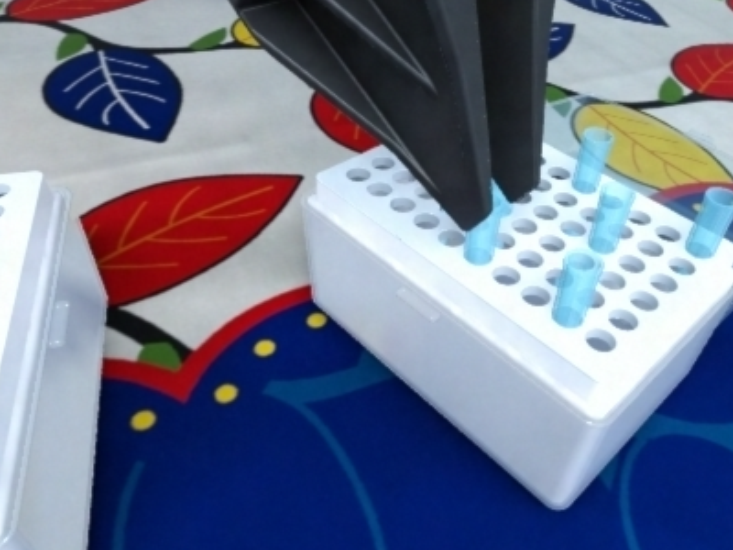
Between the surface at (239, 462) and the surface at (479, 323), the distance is 0.086 metres.
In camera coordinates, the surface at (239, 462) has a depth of 0.197 metres.
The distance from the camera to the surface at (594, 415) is 0.147 metres.
